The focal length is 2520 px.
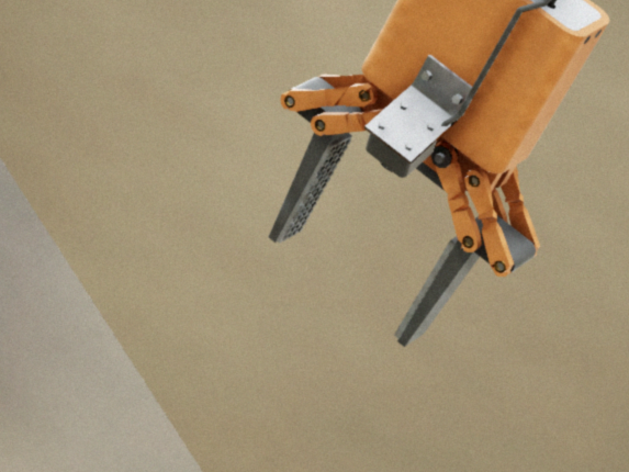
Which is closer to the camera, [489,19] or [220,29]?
[489,19]

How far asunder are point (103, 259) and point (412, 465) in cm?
40.2

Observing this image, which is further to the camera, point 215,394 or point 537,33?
point 215,394

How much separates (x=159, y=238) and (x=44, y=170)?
5.91 inches

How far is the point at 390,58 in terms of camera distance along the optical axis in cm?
115.3

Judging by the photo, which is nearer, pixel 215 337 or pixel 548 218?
pixel 215 337

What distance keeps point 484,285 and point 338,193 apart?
199 mm

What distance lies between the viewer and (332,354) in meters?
2.732

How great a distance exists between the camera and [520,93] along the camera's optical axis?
3.686 ft

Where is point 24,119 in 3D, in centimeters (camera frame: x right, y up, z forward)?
(-32.6, 13.2, 283.1)

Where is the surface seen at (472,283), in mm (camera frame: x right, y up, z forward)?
(180, -54, 2870)

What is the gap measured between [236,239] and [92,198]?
16.6cm

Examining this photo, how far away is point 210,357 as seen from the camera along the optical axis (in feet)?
8.781

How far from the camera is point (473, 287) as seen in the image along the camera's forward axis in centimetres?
286.7

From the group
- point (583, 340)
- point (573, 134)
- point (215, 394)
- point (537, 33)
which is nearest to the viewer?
point (537, 33)

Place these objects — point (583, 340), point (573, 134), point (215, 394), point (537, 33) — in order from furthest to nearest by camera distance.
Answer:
point (573, 134), point (583, 340), point (215, 394), point (537, 33)

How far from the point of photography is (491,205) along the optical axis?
1.156 metres

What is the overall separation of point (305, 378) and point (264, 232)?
20.8 centimetres

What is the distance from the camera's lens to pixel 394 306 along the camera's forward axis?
2.808m

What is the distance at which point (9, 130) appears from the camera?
9.227 feet

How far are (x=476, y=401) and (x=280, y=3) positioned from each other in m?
0.620

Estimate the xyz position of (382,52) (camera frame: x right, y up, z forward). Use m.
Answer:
(0.031, 0.084, 1.155)

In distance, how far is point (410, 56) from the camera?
1148 millimetres
